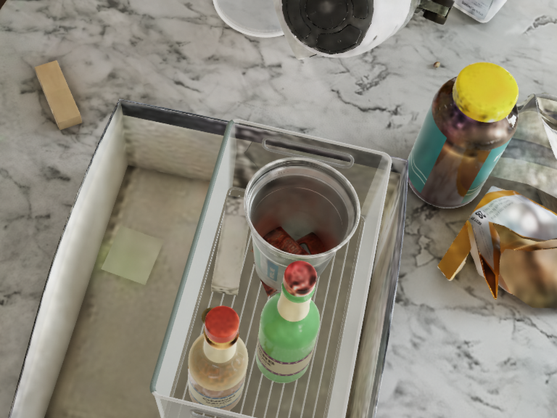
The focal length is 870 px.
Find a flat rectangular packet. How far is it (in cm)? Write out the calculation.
Position in the image: (235, 258)
Opposite edges: (223, 293), (239, 196)
Span in pixels = √((239 - 223)² + (293 - 196)²) = 98 px
Actual span ≈ 9.8 cm
Depth = focal length · actual span / span in pixels = 870 · 9.8 / 98 = 87.0 cm
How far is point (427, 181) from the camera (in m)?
0.852
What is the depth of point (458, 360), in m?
0.811
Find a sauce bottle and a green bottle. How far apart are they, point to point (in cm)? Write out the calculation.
Sauce bottle: pixel (215, 390), depth ≈ 68.9 cm
Green bottle: pixel (285, 318), depth ≈ 68.3 cm
Difference across the image ≈ 8.0 cm
Depth difference = 68.9 - 68.3 = 0.6 cm
Straight-line distance = √(difference across the image² + depth difference²) = √(8.0² + 0.6²) = 8.0 cm
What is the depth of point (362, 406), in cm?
71.9
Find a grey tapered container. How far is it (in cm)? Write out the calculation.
Position in the image: (276, 191)
Opposite edges: (250, 231), (360, 209)
Span in pixels = √((360 - 250)² + (231 - 209)²) = 112 px
Actual span ≈ 9.5 cm
Depth = focal length · actual span / span in pixels = 870 · 9.5 / 112 = 73.8 cm
